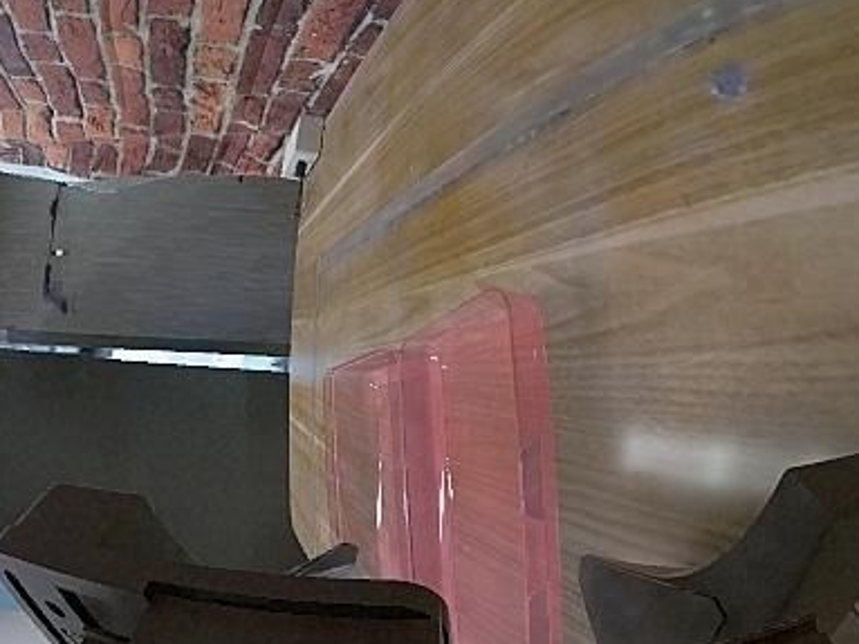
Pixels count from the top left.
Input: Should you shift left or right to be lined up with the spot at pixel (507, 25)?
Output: To center on the spot at pixel (507, 25), the arm must translate right.
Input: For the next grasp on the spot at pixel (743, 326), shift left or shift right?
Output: To line up with the spot at pixel (743, 326), the gripper must shift right.
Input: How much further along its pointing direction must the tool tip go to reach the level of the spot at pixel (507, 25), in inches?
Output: To be level with the spot at pixel (507, 25), the gripper must still advance 8.2 in.
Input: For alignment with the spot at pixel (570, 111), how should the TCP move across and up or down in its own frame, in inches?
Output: The in-plane displacement from the gripper axis to the spot at pixel (570, 111) amounts to 2.0 in to the right and 5.9 in up.
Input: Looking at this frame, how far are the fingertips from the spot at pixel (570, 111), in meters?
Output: The straight-line distance between the gripper tips and the spot at pixel (570, 111) is 0.205 m.
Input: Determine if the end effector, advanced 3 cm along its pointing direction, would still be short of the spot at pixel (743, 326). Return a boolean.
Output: false
